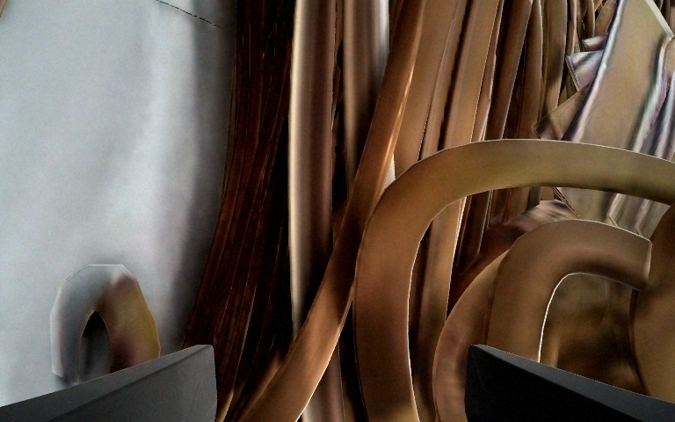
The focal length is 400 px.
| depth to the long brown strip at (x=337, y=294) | 14.8 centimeters |
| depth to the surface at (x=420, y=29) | 16.5 centimeters |
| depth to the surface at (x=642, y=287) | 14.2 centimeters |
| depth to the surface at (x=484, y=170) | 14.2 centimeters |
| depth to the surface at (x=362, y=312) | 13.8 centimeters |
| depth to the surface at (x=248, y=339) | 17.5 centimeters |
